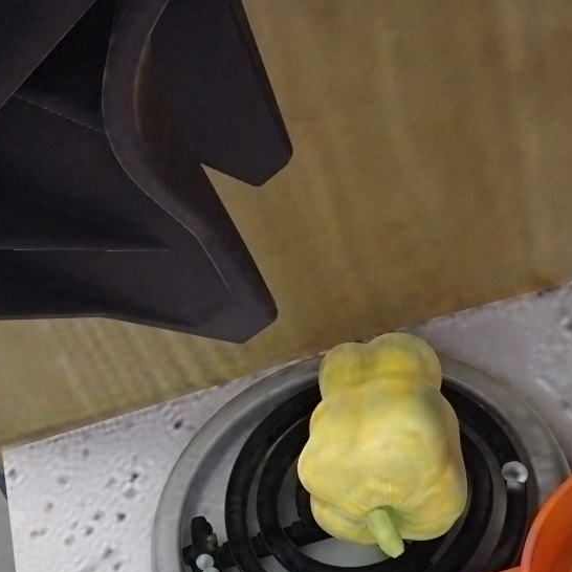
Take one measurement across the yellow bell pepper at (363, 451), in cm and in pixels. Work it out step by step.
Actual size ≈ 5.0 cm
Edges: (297, 466), (458, 430)
Size in pixels = sqrt((458 - 297)^2 + (466 - 430)^2) = 165 px
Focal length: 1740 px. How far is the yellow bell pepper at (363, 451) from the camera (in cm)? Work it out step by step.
Depth = focal length * actual size / size in pixels = 1740 * 5.0 / 165 = 52.7 cm
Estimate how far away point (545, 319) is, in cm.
58.5
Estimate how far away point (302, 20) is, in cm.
49.1
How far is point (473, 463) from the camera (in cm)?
52.9
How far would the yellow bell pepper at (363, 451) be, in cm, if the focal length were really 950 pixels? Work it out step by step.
Depth = focal length * actual size / size in pixels = 950 * 5.0 / 165 = 28.8 cm
